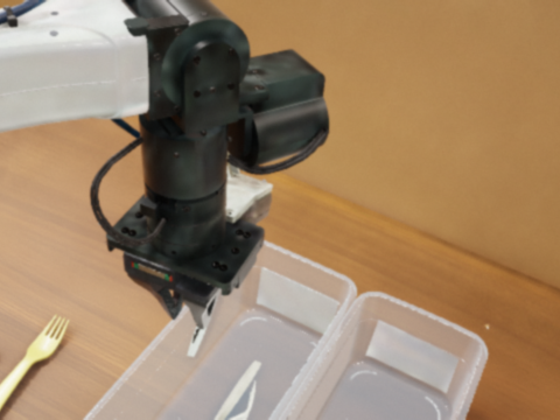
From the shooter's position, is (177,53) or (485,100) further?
(485,100)

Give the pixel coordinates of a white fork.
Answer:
(240, 387)

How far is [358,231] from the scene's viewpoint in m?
0.890

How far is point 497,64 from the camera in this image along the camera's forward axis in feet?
2.377

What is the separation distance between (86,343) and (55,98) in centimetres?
42.5

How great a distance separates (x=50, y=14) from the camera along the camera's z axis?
0.354m

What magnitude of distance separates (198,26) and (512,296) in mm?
595

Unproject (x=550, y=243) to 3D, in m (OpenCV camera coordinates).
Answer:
(0.321, 0.040, 0.813)

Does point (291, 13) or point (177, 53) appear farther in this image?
point (291, 13)

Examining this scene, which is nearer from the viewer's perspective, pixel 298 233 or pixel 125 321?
pixel 125 321

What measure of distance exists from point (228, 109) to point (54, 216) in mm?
527

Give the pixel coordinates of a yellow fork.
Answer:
(34, 352)

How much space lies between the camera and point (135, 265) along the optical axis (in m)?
0.500

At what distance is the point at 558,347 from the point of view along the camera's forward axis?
772 millimetres

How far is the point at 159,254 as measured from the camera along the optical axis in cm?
49.2

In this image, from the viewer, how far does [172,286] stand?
0.499 m

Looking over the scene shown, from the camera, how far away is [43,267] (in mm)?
799

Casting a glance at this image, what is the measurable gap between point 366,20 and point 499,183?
0.245 metres

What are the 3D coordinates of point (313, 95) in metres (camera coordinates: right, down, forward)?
(0.023, -0.078, 0.469)
